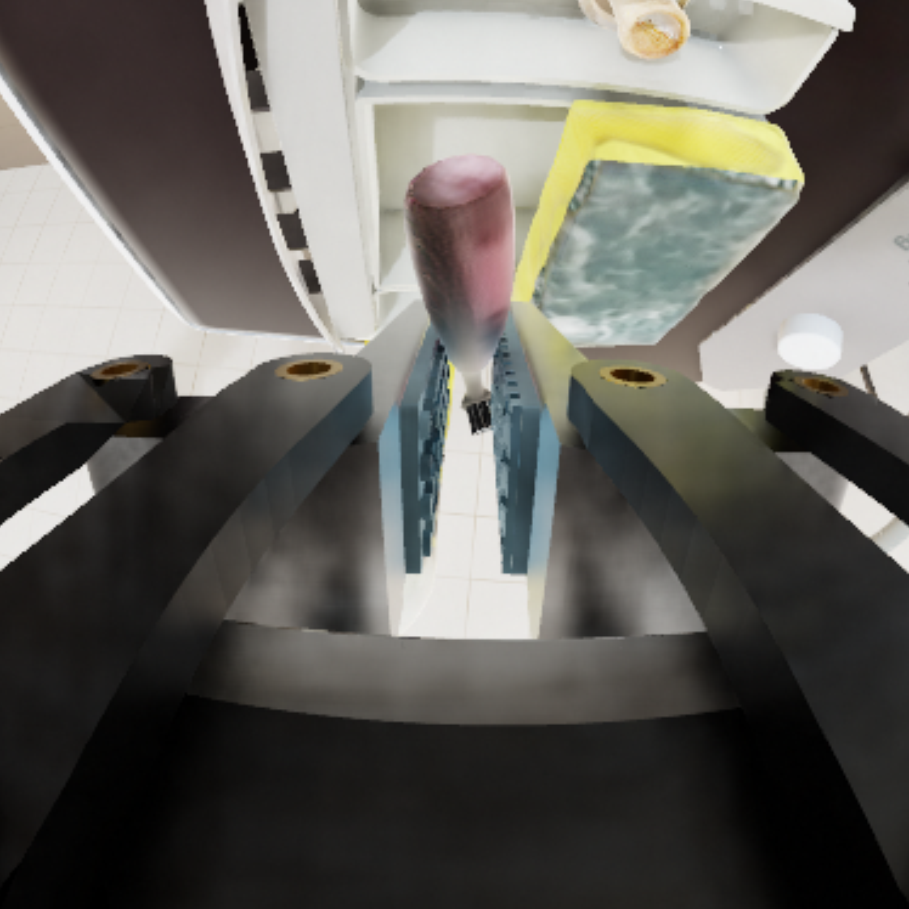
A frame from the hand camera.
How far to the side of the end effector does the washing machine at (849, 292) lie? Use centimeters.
Around 21.9 centimeters to the right.
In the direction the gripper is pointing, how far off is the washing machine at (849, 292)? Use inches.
6.5 inches along the approach axis.
